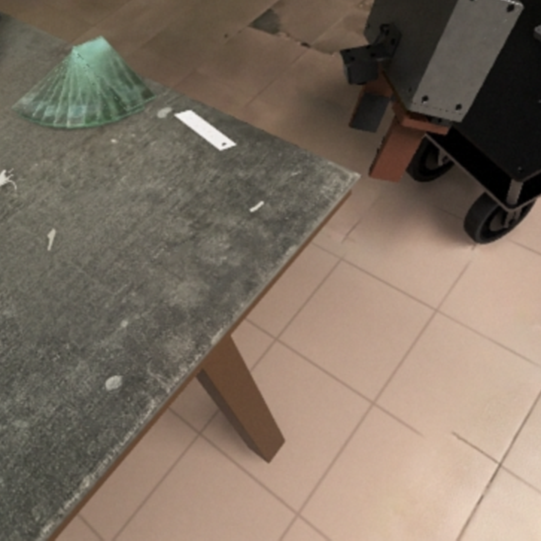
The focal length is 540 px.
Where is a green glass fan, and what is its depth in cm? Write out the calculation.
Pixel: (87, 102)
Endpoints: (54, 126), (125, 62)
Size in the image = sqrt((125 - 54)^2 + (126 - 62)^2) = 96 px
Real size ≈ 12.4 cm
Depth = focal length * real size / size in the image = 540 * 12.4 / 96 = 69.8 cm
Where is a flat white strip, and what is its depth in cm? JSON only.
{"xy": [203, 125], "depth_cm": 63.8}
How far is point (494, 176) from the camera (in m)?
1.136
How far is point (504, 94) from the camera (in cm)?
114.0
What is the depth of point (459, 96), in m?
0.372
